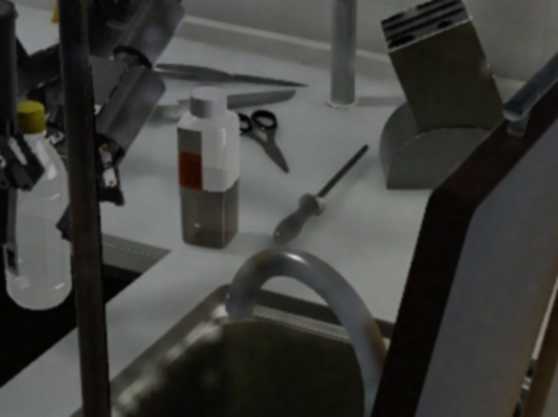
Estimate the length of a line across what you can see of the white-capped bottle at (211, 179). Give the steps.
Real span ≈ 6.9 cm
Edge pixels: (179, 179), (239, 179)
Span in the image = 239 − 179 = 60 px
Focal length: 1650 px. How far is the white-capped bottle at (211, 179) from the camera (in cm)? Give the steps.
Distance = focal length × real span / span in the image = 1650 × 6.9 / 60 = 189.8 cm
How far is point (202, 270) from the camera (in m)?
1.820
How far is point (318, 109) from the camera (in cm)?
222.7
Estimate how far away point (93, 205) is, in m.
0.920
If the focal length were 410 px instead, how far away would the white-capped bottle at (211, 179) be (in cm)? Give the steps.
Distance = focal length × real span / span in the image = 410 × 6.9 / 60 = 47.1 cm
